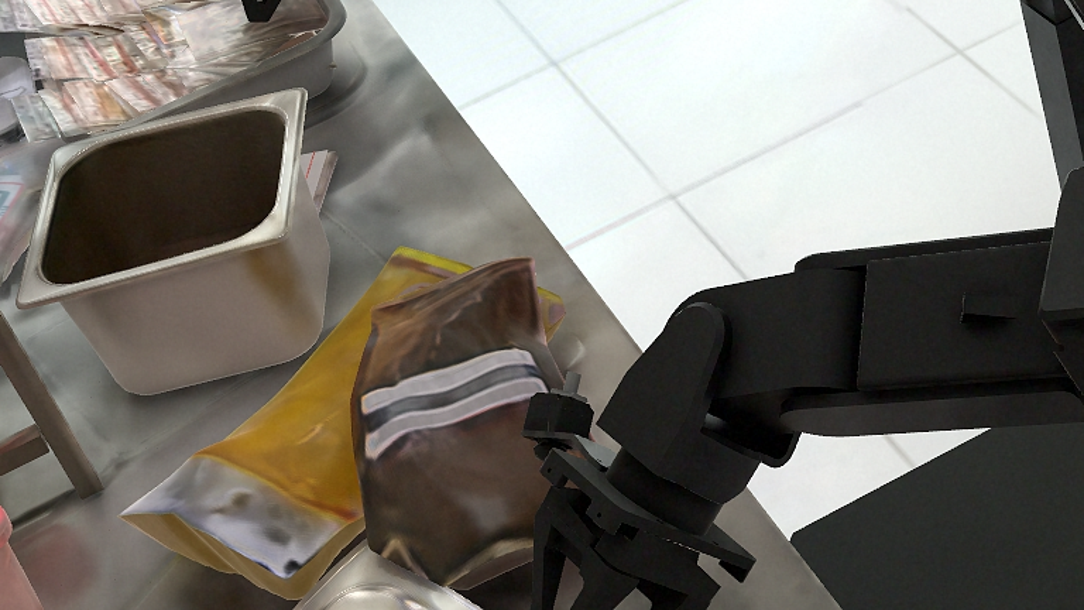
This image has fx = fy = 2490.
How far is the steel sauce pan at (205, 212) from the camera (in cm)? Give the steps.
Real size ~ 19.1 cm
Opposite edges: (18, 287), (320, 219)
Apparent size = sqrt((320 - 18)**2 + (287 - 219)**2) = 310 px
Distance = focal length * real size / apparent size = 2490 * 19.1 / 310 = 153.4 cm
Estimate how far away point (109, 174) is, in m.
1.581
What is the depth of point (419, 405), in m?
1.351
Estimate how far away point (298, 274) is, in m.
1.494
